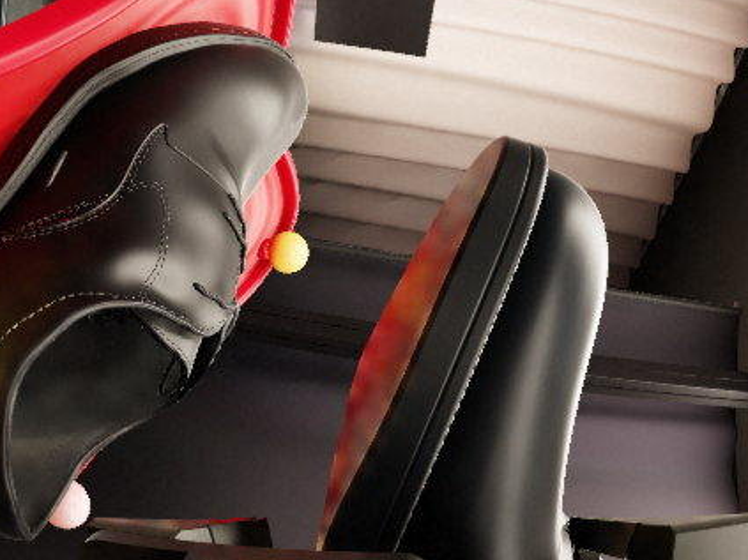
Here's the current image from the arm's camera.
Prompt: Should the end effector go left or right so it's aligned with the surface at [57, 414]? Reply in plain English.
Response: For the surface at [57, 414], it's left.

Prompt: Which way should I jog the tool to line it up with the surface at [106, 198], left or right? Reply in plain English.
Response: It's left for the surface at [106, 198].

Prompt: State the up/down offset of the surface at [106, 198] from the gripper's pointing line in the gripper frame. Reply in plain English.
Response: The surface at [106, 198] is 10.8 centimetres up.

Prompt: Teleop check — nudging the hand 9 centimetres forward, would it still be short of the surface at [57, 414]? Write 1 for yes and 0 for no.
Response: 0

